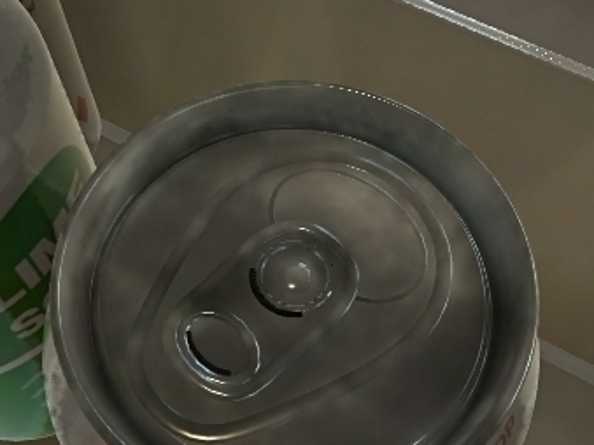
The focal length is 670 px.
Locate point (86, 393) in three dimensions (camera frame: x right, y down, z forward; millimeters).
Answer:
(-21, 17, 66)

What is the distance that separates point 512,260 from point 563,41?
7.0cm

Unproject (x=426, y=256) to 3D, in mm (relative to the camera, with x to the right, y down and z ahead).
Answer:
(15, 4, 79)

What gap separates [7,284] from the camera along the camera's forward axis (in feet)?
0.36

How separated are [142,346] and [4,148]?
4.3 centimetres

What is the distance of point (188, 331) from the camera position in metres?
0.07

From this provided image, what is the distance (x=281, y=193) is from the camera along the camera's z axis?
8.3 cm

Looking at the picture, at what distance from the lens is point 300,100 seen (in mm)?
89

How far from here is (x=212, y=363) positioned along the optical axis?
7.2 cm

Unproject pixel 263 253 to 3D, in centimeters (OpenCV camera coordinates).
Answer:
(-0.4, 0.4, 7.8)

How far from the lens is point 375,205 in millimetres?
83

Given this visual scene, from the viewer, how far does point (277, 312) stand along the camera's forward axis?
0.07 m

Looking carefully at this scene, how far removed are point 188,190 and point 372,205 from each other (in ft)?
0.07

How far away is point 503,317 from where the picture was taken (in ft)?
0.26

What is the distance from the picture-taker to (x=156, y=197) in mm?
83

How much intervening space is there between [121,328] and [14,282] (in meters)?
0.05
